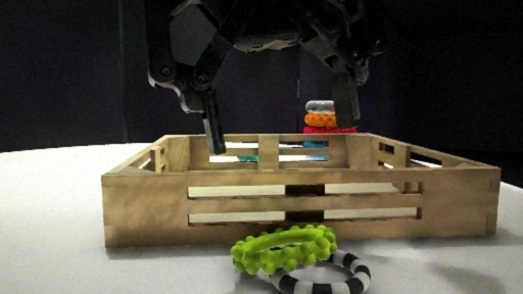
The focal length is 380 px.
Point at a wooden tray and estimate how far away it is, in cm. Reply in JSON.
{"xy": [355, 190], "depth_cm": 43.2}
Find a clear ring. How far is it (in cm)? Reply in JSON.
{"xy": [327, 106], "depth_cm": 64.6}
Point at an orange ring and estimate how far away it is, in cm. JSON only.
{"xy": [329, 121], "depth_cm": 64.8}
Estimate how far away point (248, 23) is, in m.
0.222
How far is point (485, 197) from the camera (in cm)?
29.4
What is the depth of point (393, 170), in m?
0.285
